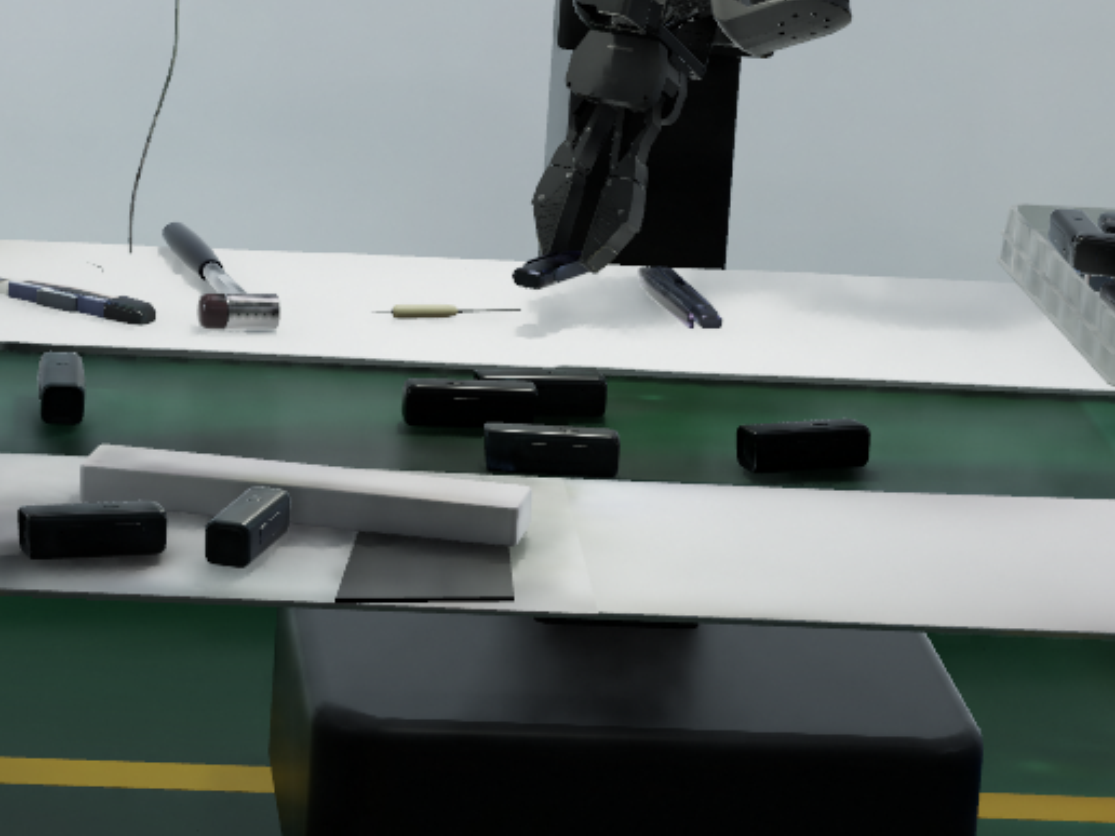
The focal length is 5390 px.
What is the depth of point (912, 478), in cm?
388.4
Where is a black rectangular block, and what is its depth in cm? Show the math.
Position in the image: (854, 437)
Opposite edges: (737, 450), (870, 441)
Apparent size = sqrt((870 - 737)^2 + (450 - 441)^2) = 133 px
True size ≈ 9.7 cm
Distance = focal length * true size / apparent size = 5390 * 9.7 / 133 = 393.1 cm
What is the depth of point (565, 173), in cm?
426.5
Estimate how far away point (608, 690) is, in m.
4.664
